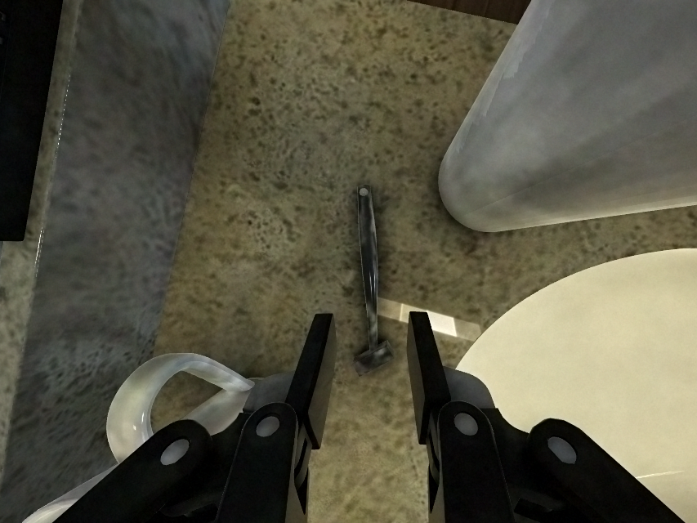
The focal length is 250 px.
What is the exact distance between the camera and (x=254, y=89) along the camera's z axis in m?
0.194

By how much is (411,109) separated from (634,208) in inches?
5.96

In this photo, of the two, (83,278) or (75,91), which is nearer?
(75,91)

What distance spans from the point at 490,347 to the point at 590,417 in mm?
169

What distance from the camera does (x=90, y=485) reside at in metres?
0.110

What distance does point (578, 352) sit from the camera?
29.1 centimetres

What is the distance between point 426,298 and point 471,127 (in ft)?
0.384

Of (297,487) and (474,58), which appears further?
(474,58)

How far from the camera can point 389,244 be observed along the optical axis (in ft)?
0.595

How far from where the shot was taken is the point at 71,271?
0.508 feet

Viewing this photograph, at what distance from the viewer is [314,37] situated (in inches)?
7.21

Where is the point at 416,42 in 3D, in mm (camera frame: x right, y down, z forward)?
(50, -151, 169)

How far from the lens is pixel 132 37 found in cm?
14.8

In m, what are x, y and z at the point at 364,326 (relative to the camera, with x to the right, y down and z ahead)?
(0.015, 0.048, 0.189)

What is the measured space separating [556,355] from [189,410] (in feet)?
1.332

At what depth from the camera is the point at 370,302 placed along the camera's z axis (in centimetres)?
17.6

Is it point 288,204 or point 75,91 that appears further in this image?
point 288,204

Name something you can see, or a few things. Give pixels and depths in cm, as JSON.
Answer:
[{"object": "dark grey razor", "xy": [384, 351], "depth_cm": 17.5}]
